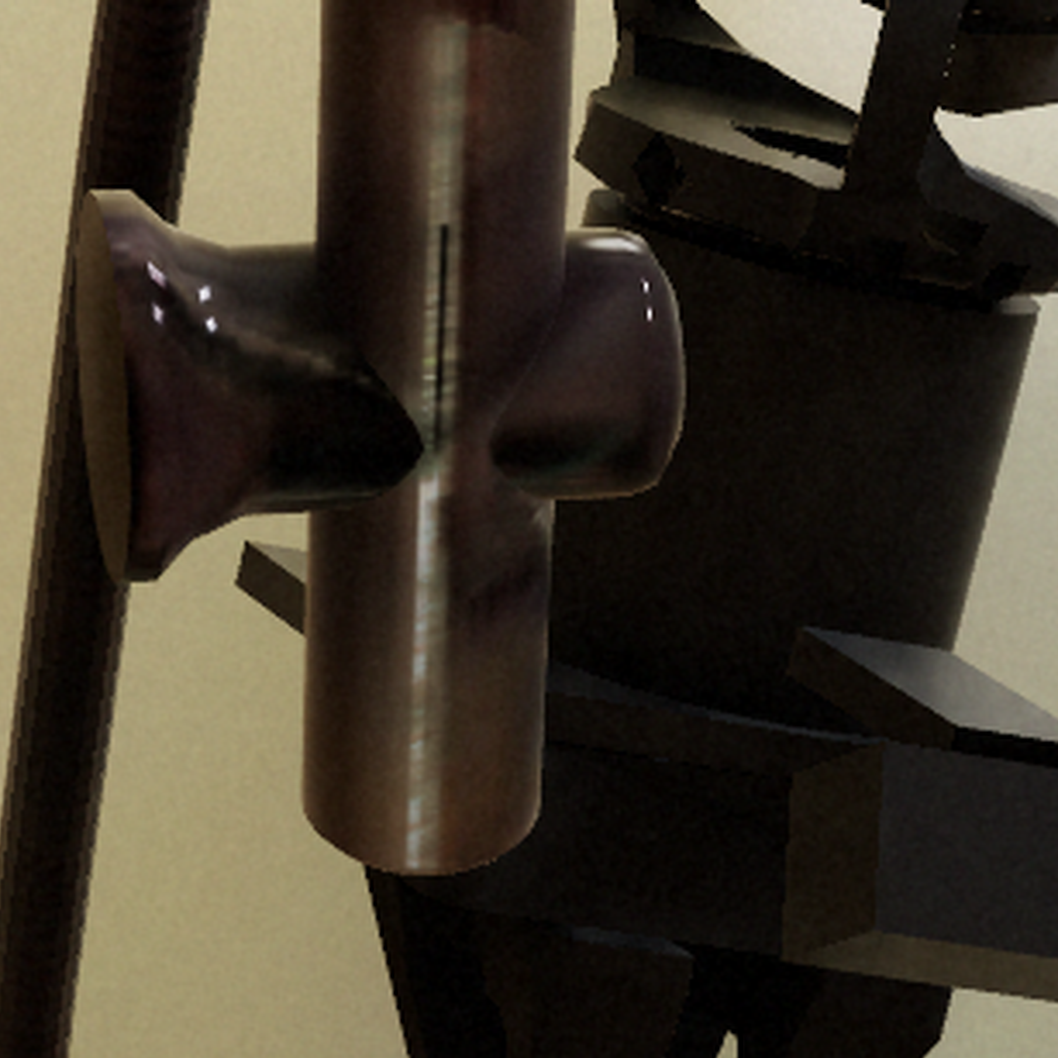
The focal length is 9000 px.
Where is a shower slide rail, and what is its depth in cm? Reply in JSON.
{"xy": [442, 404], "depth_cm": 96.0}
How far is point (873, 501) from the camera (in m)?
1.083
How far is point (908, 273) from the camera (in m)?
1.069
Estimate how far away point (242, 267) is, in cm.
96.1
